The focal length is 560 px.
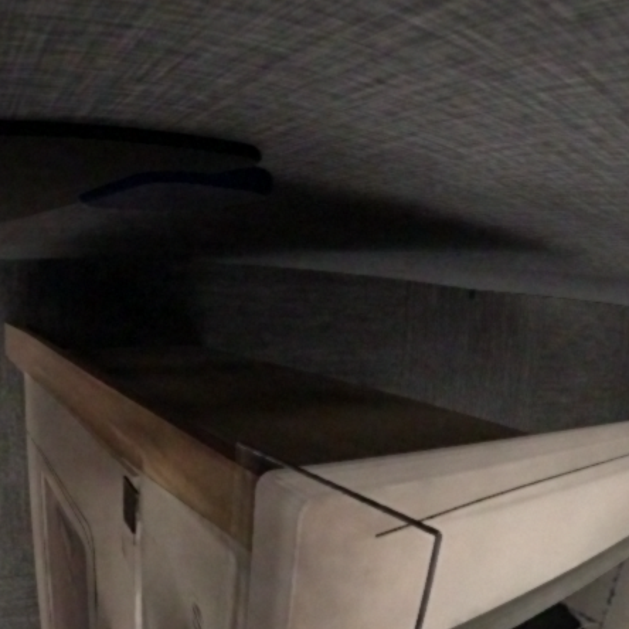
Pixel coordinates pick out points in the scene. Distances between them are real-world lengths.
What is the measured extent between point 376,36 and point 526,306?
4.192ft

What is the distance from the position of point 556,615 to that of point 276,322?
0.708 m

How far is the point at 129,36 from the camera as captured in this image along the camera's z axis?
81 millimetres

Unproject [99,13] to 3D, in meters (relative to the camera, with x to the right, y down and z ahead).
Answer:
(-0.028, -0.046, 0.071)

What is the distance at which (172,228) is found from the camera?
36.4 centimetres

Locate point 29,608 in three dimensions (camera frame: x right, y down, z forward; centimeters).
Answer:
(-39.2, 40.9, 63.8)

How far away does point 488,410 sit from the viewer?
1.203m

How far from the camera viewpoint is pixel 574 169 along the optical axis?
5.76 inches

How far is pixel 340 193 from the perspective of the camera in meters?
0.225

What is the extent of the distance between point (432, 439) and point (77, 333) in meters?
0.517

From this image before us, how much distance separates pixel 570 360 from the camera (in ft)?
4.663

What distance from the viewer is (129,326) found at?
72.0 centimetres

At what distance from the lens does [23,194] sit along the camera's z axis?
7.13 inches

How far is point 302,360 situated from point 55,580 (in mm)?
566

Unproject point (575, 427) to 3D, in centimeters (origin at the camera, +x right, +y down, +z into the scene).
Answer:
(75.6, 27.4, 148.3)

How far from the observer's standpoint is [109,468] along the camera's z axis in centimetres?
22.5

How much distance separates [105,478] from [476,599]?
0.167 metres

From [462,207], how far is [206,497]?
156 millimetres
